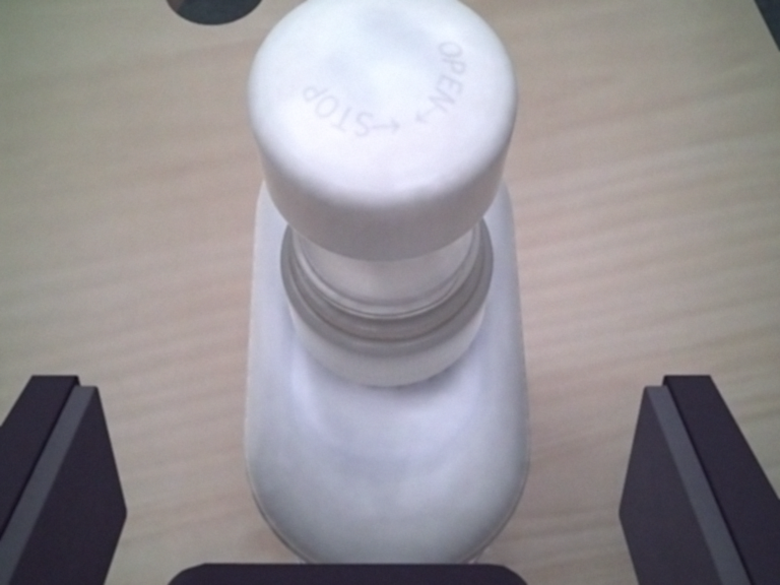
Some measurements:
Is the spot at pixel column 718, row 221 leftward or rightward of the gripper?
Right
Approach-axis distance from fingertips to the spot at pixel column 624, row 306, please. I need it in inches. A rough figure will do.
8 in
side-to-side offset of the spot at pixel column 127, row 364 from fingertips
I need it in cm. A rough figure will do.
Left by 10 cm
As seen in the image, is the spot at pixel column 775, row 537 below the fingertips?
Yes
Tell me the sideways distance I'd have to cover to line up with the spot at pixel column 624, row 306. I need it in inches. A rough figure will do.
Right by 4 in
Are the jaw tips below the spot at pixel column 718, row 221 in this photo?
Yes
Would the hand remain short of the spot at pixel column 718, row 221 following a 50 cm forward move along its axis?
No
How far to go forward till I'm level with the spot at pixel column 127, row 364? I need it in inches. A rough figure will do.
7 in
